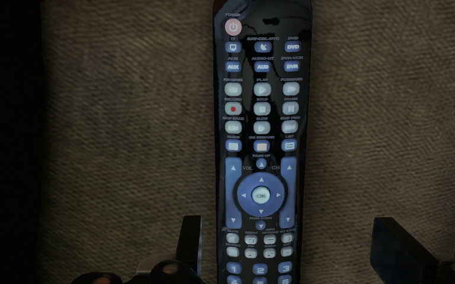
Question: I'm aiming for the point at [102, 200]: left or right from here?
Answer: left

Question: Where does the point at [357, 26] sit, left or right, with respect to the gripper?
Answer: right

Question: What's the lateral misalignment of the point at [32, 239] relative to the jaws, in m? Just the number. Use signs: + is right.
Answer: -0.126

Question: please estimate depth for the point at [102, 200]
Use m. Just the number.
Answer: 0.237

Question: Report the distance the point at [357, 26] lies ahead of the fingertips along the gripper's heading. Use m. Just the number.
Answer: 0.070

